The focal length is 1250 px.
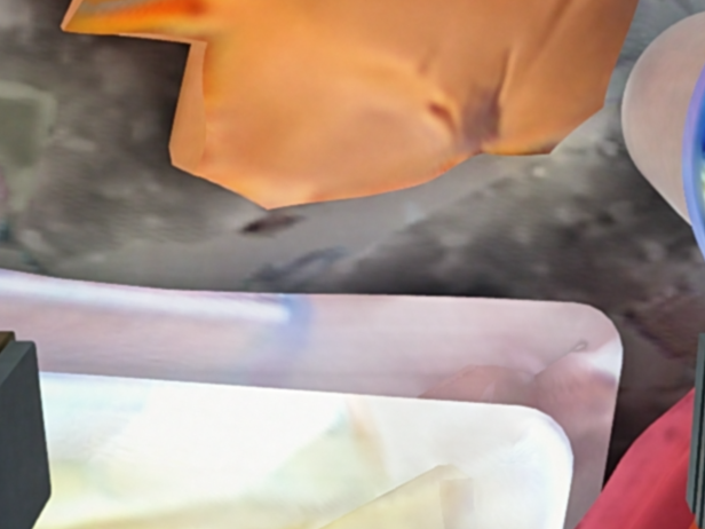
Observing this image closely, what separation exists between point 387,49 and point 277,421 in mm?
84

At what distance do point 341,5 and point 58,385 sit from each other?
0.099 metres

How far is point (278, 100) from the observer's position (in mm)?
242

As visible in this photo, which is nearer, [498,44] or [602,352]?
[498,44]

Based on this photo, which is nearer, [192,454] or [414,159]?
[414,159]

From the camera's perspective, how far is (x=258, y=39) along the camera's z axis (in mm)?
245

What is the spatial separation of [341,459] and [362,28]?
9.6 cm

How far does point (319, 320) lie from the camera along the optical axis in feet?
0.938

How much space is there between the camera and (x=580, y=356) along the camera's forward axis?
0.959ft

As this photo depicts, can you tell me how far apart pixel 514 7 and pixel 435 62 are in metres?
0.021

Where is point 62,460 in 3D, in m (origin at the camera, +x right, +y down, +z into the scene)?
(-0.063, 0.043, 0.277)

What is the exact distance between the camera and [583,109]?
25.9 centimetres

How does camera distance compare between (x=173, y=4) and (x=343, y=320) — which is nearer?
(x=173, y=4)

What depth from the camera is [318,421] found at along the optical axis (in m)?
0.271

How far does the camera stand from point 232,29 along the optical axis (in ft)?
0.809

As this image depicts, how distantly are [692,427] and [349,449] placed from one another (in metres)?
0.124

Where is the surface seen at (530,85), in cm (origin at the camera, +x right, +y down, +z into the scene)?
(3.6, -3.7, 25.5)

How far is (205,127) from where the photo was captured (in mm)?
245

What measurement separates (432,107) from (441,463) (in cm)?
8.3

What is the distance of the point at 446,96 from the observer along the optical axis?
24.2 centimetres

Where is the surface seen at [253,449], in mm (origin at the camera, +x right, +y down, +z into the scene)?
(-22, 40, 275)
